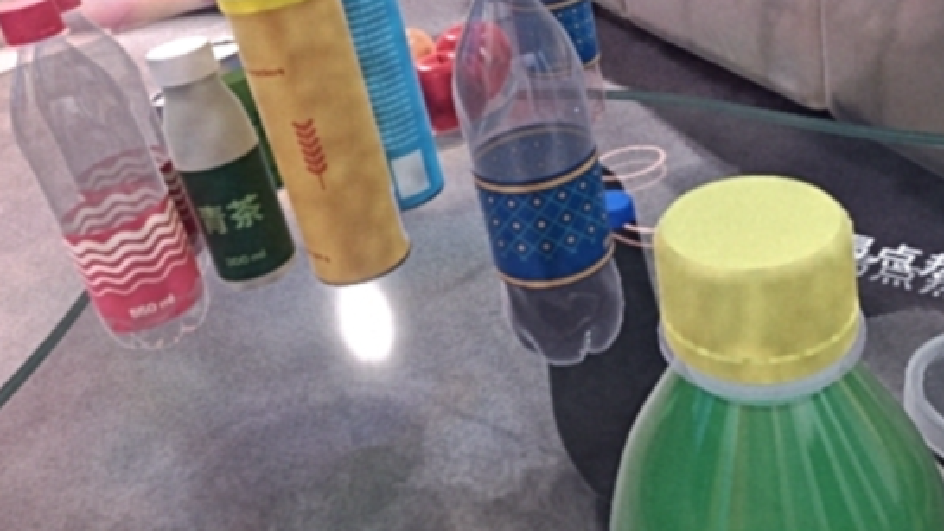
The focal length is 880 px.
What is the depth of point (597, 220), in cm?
43.9
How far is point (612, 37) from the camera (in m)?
2.07
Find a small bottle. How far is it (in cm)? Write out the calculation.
Position in the image: (194, 106)
Edges: (176, 40), (263, 286)
Apparent size = sqrt((263 - 176)**2 + (286 - 40)**2) = 261 px
True size ~ 17.2 cm
Distance from the camera = focal length * true size / apparent size = 880 * 17.2 / 261 = 58.0 cm
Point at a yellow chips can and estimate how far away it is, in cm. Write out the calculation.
Position in the image: (317, 146)
Edges: (273, 154), (376, 124)
Apparent size = sqrt((376 - 273)**2 + (154 - 124)**2) = 107 px
True size ~ 6.7 cm
Distance from the camera = focal length * true size / apparent size = 880 * 6.7 / 107 = 55.1 cm
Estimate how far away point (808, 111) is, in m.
1.53
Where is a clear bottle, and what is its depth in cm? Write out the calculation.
Position in the image: (531, 89)
Edges: (470, 163), (596, 138)
Apparent size = sqrt((596 - 470)**2 + (163 - 138)**2) = 128 px
True size ~ 6.2 cm
Distance from the camera = focal length * true size / apparent size = 880 * 6.2 / 128 = 42.6 cm
